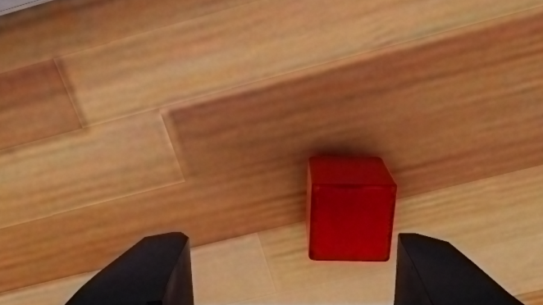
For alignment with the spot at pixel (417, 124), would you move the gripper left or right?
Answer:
right
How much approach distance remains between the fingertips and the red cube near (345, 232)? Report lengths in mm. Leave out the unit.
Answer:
41
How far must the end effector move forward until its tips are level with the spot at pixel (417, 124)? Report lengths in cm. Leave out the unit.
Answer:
7.1
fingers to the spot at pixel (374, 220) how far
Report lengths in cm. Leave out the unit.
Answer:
5.1
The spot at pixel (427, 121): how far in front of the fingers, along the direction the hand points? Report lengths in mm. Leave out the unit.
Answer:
71
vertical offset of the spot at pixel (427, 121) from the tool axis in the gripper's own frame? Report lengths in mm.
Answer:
up: 19
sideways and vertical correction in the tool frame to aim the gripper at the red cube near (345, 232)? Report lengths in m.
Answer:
right: 0.019, down: 0.013
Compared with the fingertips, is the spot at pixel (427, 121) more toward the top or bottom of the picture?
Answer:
top
